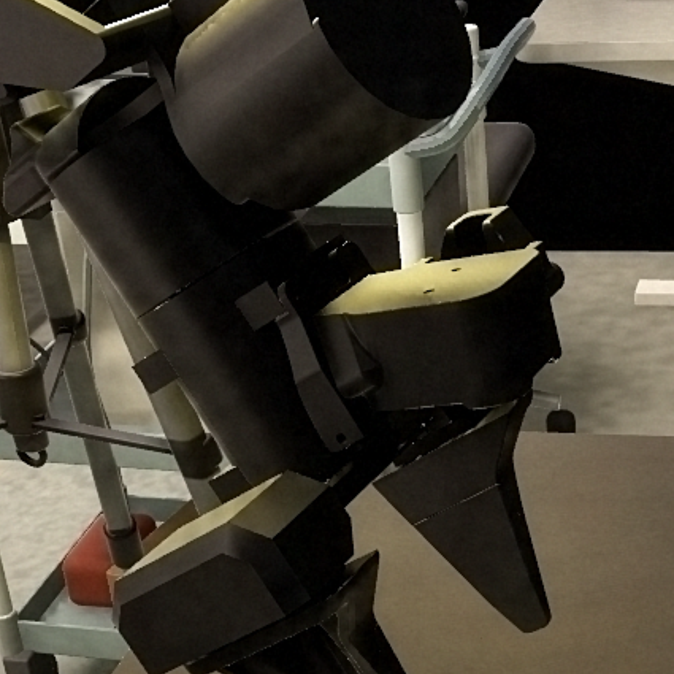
The spot at 248,175 appears at a camera distance of 0.436 metres.
The camera sees the spot at 670,48 at a depth of 1.934 metres.
The spot at 462,631 appears at a camera distance of 0.874 metres.
Between the spot at 340,18 and the spot at 514,409, the object deeper in the scene is the spot at 514,409.
